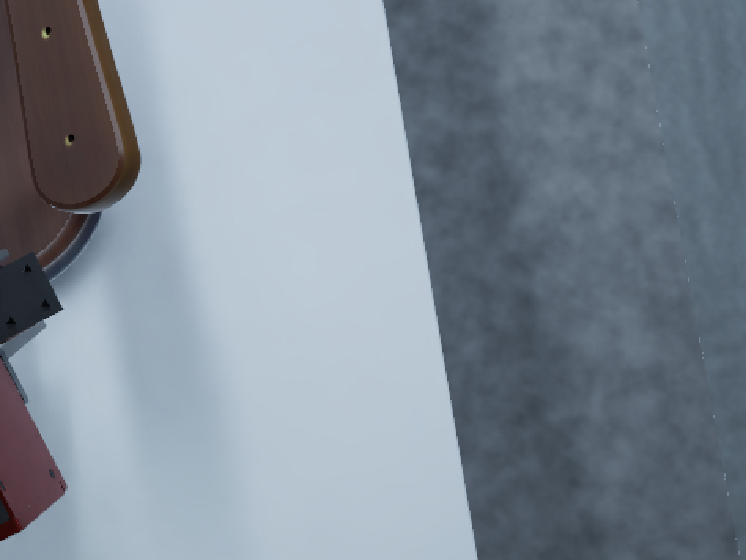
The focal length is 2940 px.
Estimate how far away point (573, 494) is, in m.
2.16
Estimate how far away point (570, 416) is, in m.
2.17
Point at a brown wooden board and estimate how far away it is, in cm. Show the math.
Pixel: (48, 29)
Endpoints: (12, 46), (105, 29)
Size in pixels = √((105 - 12)² + (46 - 29)²) = 95 px
Physical size ≈ 4.0 cm
Depth = focal length × physical size / size in pixels = 2940 × 4.0 / 95 = 123.8 cm
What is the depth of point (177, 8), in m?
1.41
